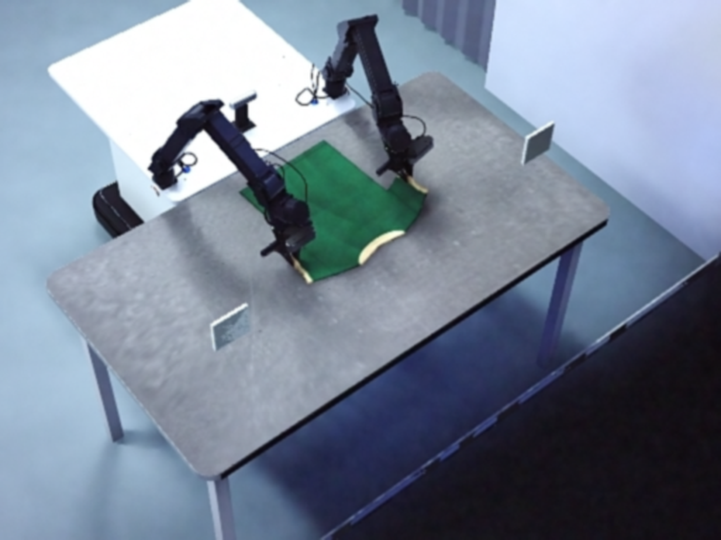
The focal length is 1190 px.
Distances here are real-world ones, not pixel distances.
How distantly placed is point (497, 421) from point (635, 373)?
51.1 cm

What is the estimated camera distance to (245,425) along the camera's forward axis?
285.9 centimetres

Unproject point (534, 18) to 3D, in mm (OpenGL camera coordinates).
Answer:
(630, 910, -4317)

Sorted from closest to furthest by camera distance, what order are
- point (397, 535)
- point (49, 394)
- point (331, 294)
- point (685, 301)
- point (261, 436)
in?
point (261, 436) → point (331, 294) → point (397, 535) → point (49, 394) → point (685, 301)

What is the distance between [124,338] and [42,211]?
144.7 centimetres

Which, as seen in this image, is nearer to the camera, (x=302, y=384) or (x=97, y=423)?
(x=302, y=384)

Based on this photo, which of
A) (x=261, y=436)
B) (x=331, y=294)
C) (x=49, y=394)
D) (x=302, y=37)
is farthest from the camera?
(x=302, y=37)

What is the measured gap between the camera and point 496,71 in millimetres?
4655

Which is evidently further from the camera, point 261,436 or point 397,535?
point 397,535

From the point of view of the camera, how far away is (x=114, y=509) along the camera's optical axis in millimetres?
3545

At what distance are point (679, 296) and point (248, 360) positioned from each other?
1787 mm

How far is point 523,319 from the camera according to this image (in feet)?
13.22

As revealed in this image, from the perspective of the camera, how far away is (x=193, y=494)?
3.58 meters

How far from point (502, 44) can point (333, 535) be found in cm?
205.6

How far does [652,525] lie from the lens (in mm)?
3548

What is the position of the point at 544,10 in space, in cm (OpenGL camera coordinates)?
(65.5, 92.6, -425.0)

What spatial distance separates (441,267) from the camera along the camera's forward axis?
3185mm

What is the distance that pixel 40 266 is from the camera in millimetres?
4136

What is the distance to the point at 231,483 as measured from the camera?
3.61 metres

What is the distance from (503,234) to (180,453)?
3.527 ft

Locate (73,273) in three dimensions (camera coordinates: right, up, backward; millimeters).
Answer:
(-756, -9, -3147)

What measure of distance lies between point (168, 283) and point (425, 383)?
107.1 cm
